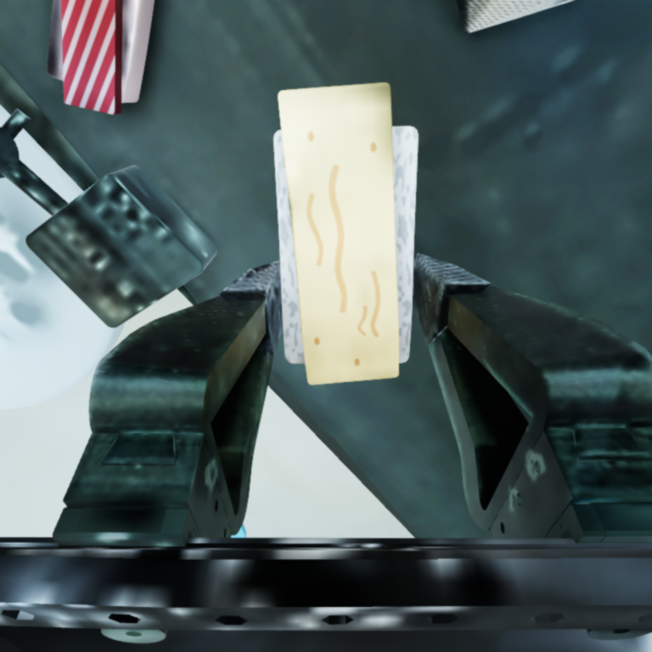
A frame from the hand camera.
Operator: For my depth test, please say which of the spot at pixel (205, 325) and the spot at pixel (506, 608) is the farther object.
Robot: spot at pixel (205, 325)
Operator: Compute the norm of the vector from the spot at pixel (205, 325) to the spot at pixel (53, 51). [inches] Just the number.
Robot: 8.0
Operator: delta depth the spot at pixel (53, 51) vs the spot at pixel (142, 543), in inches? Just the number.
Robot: 5.9
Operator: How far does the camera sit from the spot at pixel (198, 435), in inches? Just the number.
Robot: 3.1
